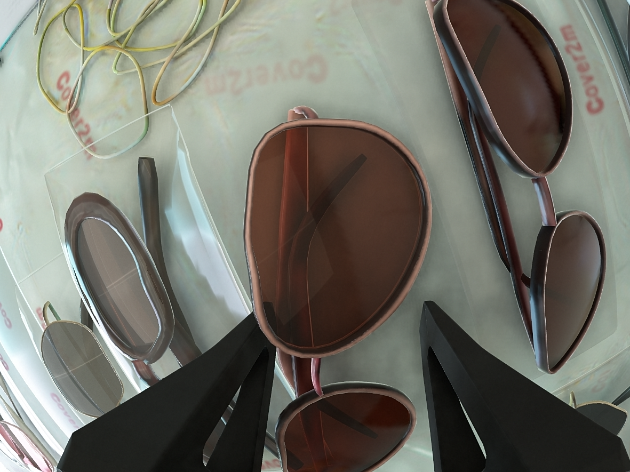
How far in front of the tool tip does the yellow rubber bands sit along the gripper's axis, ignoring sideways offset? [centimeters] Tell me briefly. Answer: It's 5 cm.
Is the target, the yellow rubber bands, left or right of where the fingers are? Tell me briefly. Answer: Should be left.
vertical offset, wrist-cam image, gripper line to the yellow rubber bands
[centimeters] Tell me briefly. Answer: The yellow rubber bands are 10 cm up.
